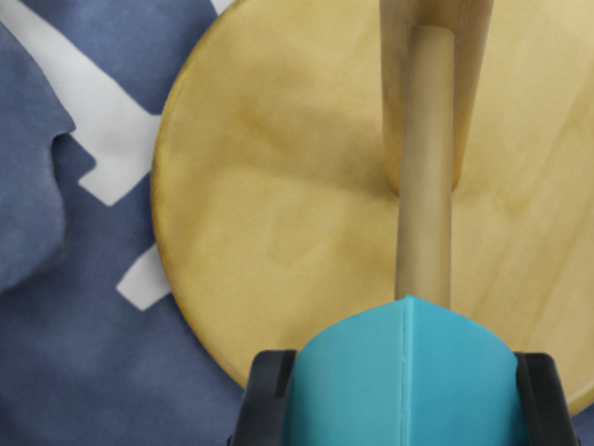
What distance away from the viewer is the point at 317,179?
32.8cm

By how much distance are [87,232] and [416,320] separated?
22.0 centimetres

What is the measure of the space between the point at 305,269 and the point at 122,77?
0.296 feet

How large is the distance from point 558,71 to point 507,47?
0.017m

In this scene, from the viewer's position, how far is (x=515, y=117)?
32.8 cm

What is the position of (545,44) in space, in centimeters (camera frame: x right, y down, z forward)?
(7.6, -5.4, 33.3)

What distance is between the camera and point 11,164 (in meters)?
0.321

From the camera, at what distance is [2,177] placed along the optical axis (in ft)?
1.051

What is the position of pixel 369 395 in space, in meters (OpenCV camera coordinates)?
(0.009, 0.021, 0.137)

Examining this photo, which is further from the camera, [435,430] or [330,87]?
[330,87]

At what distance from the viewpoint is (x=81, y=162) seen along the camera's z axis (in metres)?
0.349

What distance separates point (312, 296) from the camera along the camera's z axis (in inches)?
12.56

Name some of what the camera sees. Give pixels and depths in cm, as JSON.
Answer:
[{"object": "teal clip", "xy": [390, 380], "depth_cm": 13.5}]

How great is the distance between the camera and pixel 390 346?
0.138 metres

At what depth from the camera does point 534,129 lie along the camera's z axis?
0.326m

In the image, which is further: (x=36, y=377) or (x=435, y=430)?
(x=36, y=377)

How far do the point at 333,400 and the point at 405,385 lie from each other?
13mm

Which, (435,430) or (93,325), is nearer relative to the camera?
(435,430)
